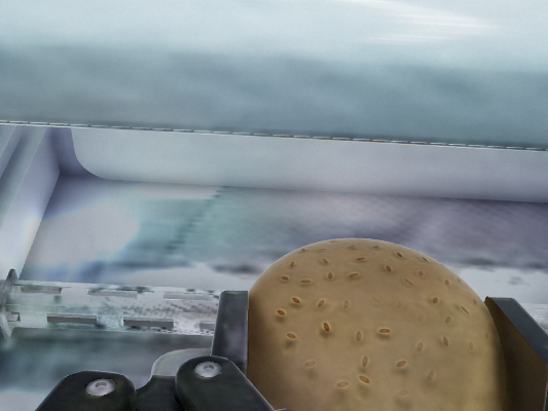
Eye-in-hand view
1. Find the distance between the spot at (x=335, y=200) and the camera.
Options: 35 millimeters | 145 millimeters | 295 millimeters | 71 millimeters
295 millimeters
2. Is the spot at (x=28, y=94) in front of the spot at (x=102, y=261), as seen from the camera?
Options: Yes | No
Yes
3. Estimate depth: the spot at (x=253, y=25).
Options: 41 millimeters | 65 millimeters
65 millimeters
